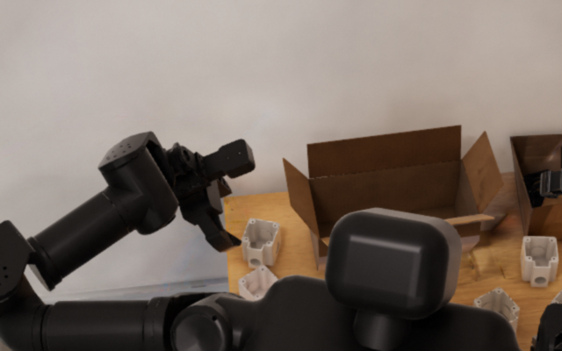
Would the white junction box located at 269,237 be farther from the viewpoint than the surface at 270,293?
yes
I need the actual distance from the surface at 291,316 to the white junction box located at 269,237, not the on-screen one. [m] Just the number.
0.6
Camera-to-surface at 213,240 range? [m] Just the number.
2.0
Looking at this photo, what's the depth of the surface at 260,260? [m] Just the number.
2.1
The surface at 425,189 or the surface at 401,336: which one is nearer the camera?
surface at 401,336
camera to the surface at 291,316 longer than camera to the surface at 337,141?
no
